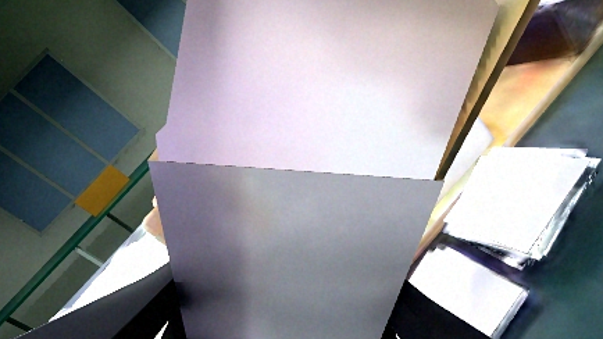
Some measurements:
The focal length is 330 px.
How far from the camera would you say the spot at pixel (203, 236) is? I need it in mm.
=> 68
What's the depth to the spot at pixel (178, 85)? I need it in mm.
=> 51
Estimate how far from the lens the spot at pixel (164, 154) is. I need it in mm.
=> 57
